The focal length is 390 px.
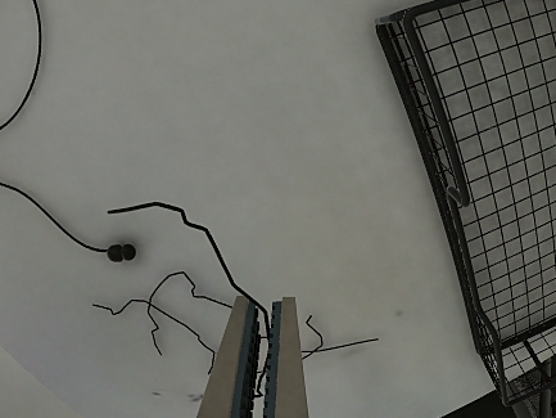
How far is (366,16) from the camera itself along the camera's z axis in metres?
0.172

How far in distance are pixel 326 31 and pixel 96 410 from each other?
14.28 inches

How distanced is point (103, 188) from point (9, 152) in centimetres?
7.2

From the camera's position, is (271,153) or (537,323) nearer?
(271,153)

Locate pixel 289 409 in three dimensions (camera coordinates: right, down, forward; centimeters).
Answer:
(0.2, 4.8, 8.5)

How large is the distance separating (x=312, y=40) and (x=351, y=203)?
90 millimetres

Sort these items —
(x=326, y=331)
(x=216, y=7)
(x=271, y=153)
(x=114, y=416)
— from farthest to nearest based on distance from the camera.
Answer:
(x=114, y=416) → (x=326, y=331) → (x=271, y=153) → (x=216, y=7)

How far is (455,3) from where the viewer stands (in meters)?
0.117

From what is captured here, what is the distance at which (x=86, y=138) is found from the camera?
0.203 meters

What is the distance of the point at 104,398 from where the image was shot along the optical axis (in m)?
0.300

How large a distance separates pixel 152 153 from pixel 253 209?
0.210ft

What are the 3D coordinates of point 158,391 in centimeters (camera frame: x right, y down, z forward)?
(-10.0, 14.9, 28.9)

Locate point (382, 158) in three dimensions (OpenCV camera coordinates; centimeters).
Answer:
(5.5, -2.7, 20.3)

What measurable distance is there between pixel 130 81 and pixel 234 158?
7.0 cm

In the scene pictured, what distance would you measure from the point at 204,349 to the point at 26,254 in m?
0.146

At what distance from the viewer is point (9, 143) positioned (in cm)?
20.4

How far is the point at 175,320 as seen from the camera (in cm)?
25.1

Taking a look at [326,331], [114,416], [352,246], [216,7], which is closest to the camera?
[216,7]

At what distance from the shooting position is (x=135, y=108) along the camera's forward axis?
0.641ft

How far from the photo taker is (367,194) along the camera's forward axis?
0.211 m

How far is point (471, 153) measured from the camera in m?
0.199

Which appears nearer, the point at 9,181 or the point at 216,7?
the point at 216,7
